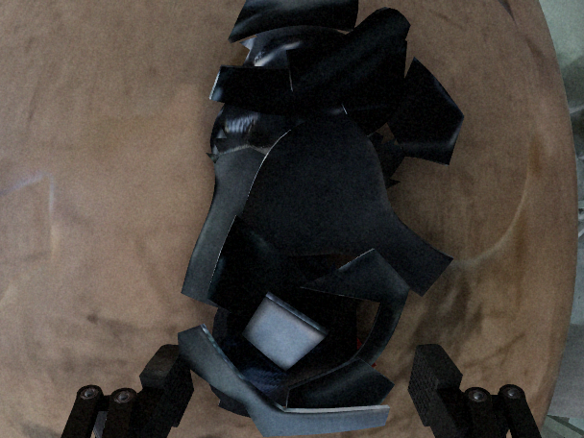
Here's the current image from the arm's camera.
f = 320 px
Pixel (406, 378) sits 0.070 m from the gripper's fingertips.
From the end effector fingertips to pixel (33, 180) it is 0.138 m.
The left/right displacement of pixel (465, 59) relative to the tool tip is 0.089 m to the right.
In the wrist camera image, pointing straight at pixel (465, 59) requires the gripper to move up.
In camera coordinates, pixel (465, 59) has a depth of 0.137 m.
